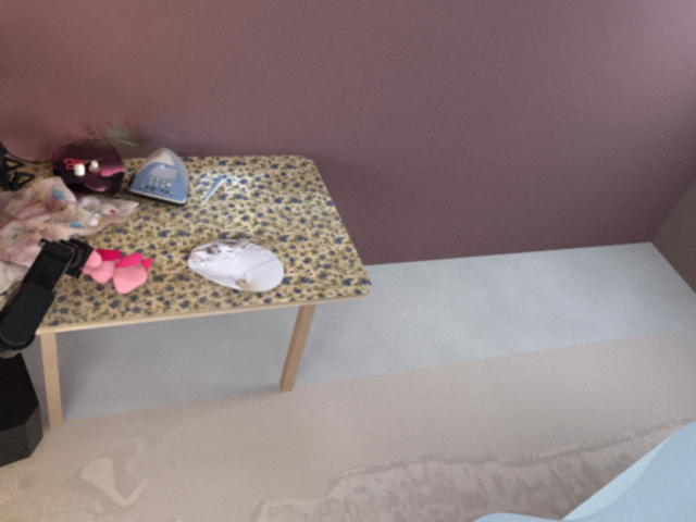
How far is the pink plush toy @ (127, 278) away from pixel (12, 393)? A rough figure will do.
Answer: 67 centimetres.
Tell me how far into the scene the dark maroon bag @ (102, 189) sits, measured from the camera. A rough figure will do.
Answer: 245 centimetres.
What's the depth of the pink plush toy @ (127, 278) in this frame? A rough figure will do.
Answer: 216 centimetres.
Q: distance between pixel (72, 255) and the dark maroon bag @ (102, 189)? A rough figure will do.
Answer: 57 centimetres.
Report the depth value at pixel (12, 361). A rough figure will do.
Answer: 251 centimetres.
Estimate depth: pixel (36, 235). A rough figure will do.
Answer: 224 centimetres.
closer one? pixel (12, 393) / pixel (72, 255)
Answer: Pixel (72, 255).
